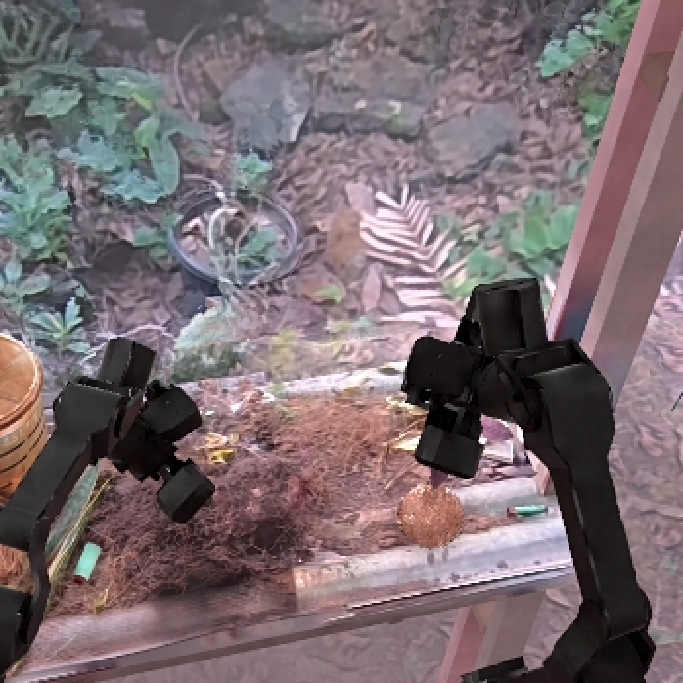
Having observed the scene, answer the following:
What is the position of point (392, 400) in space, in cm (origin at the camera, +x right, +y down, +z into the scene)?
(7.2, 8.4, 173.3)

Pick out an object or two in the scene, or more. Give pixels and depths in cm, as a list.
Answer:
- brown coir ball [437,517]: 153.5 cm

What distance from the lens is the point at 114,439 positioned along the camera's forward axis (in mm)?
1286

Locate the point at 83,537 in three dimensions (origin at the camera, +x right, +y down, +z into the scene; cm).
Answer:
(-32.8, 24.8, 152.4)

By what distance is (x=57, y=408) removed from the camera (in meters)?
1.26

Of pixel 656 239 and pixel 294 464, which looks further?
pixel 294 464

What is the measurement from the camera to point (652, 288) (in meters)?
1.41

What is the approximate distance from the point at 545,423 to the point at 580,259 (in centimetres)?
48.1

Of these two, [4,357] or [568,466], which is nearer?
[568,466]

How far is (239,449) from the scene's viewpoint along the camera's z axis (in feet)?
5.38

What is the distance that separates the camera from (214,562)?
150.1 cm

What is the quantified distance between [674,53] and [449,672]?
126.7 centimetres

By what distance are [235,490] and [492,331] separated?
1.865ft

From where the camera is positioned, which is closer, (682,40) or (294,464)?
(682,40)

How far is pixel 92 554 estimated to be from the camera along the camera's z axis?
1.49 meters

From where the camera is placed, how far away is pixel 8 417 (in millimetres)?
1442

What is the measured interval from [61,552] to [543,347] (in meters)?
0.73

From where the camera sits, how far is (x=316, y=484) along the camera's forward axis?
1605mm
